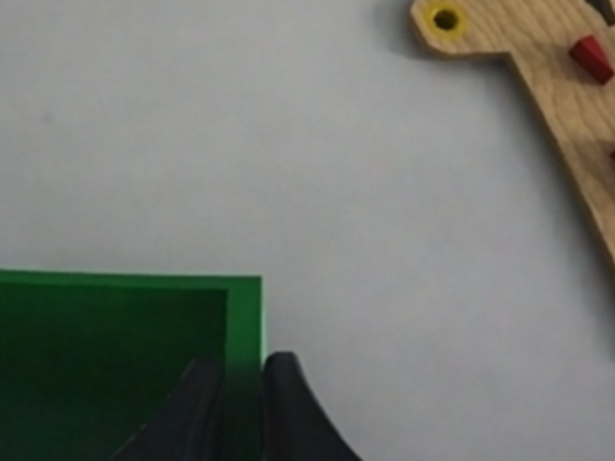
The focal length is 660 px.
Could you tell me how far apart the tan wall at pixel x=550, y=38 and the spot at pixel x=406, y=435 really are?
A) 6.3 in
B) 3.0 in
A)
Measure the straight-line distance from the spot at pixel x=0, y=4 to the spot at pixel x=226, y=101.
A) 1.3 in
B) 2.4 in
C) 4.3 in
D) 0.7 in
C)
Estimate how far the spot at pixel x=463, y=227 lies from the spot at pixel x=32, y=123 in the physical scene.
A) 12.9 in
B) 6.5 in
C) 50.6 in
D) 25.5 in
B)
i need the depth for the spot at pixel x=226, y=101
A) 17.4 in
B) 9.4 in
B)
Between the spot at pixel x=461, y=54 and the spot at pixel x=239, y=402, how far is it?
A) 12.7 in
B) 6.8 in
B)
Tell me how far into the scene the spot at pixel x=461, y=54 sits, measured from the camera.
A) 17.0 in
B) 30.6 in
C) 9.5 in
C)
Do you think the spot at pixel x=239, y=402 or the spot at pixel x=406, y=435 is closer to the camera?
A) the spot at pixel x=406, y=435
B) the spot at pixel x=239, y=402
B)
